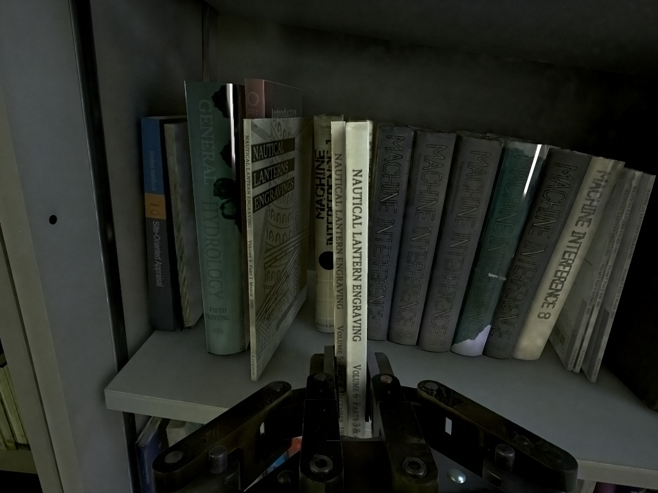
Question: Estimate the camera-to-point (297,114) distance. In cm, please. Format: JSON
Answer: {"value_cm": 44.0}

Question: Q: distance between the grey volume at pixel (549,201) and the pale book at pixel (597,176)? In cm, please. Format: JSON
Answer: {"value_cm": 5.3}

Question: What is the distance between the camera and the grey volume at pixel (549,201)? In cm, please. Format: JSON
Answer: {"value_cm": 36.4}

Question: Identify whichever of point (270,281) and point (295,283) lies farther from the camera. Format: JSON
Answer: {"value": "point (295,283)"}

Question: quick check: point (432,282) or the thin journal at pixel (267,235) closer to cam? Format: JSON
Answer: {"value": "thin journal at pixel (267,235)"}

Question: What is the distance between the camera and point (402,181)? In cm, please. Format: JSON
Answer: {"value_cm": 36.8}

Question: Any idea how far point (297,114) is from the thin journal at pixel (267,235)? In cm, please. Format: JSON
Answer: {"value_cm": 19.3}

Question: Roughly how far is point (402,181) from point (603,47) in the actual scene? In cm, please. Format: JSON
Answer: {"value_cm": 24.2}

